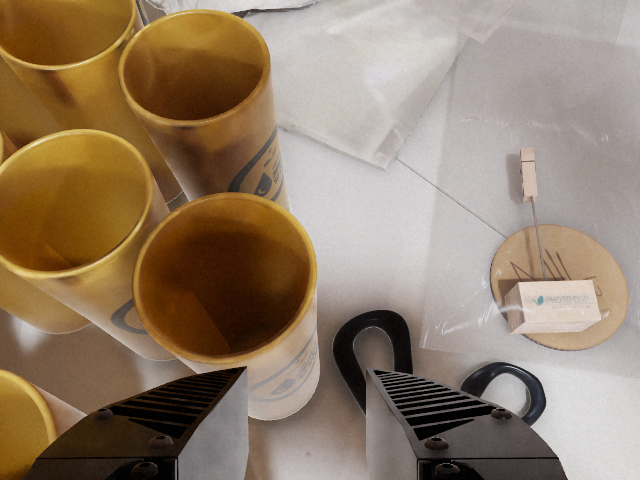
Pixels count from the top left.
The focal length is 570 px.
Depth reading at the black handled scissors at pixel <352, 371>? Use centimeters. Round it. Just the number.

31

Where along the depth axis is the gold cup at pixel <249, 299>, counting from the camera? Use centimeters. Round it. Just the number.

30

Tell me how far into the scene the spot at <402, 144> sits, measured from the camera. Use centimeters. Round it. Just the number.

39

I'd like the distance from the camera to the spot at <79, 66>. Use centimeters. Round it. Just the number.

25

What distance is the spot at <91, 311> from the camera at? Use centimeters. Round it. Just the number.

24

When you look at this picture and think about how far things are from the camera, which would you say is nearer, the spot at <493, 411> or the spot at <216, 218>?

spot at <493, 411>

I need to know which is nearer the camera, the spot at <216, 157> or the spot at <552, 466>.

spot at <552, 466>

